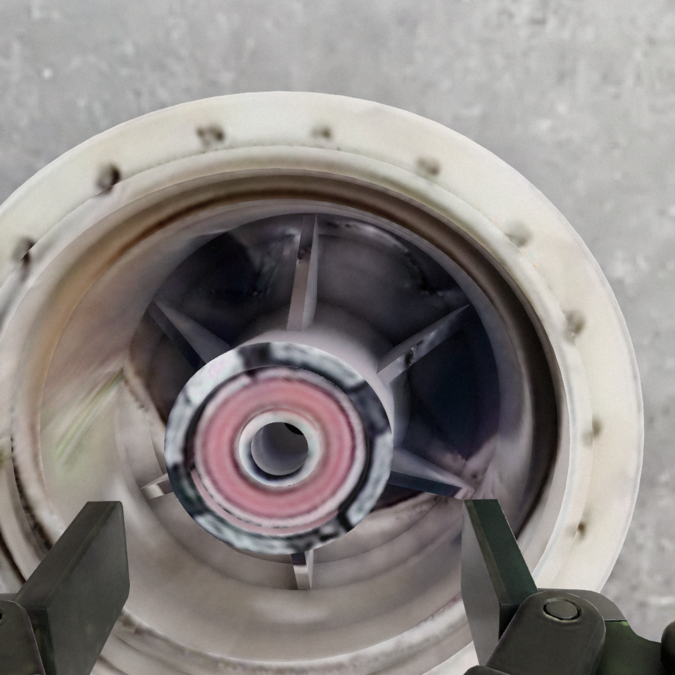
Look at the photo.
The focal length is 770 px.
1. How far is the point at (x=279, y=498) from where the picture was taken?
Roughly 16.7 centimeters from the viewpoint.
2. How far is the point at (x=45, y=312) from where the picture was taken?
Roughly 17.5 centimeters from the viewpoint.
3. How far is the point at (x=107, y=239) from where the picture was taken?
Roughly 17.4 centimeters from the viewpoint.
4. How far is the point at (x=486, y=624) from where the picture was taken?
Roughly 12.7 centimeters from the viewpoint.
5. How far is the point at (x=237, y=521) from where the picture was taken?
Roughly 16.6 centimeters from the viewpoint.
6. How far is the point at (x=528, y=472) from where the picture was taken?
Roughly 18.4 centimeters from the viewpoint.
